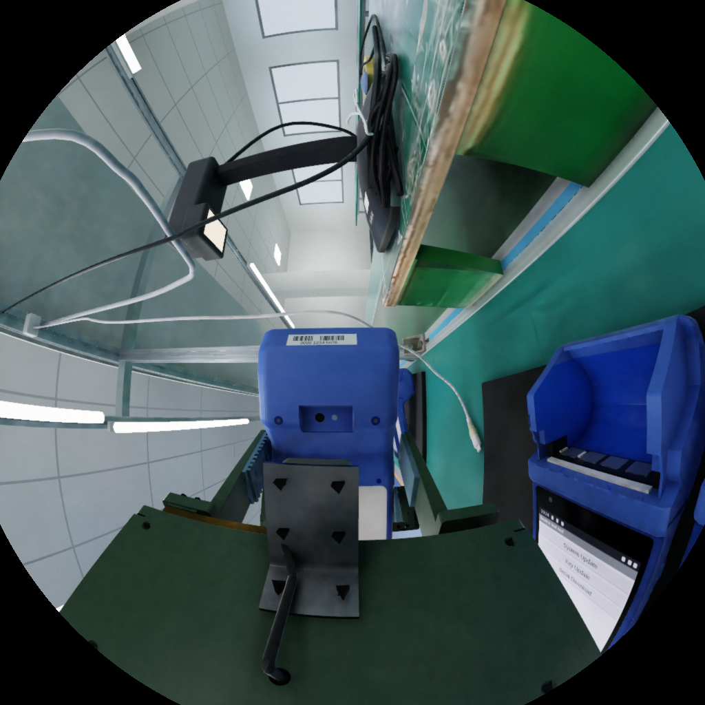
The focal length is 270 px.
Looking through the camera, the black cable coil located at (385, 188) is about 6.6 inches away.
The distance of the black cable coil located at (385, 188) from the spot at (608, 325) is about 6.7 inches.
The camera sees the white usb cable located at (295, 313) at a depth of 10.1 inches.
The depth of the spot at (608, 325) is 4.1 inches.
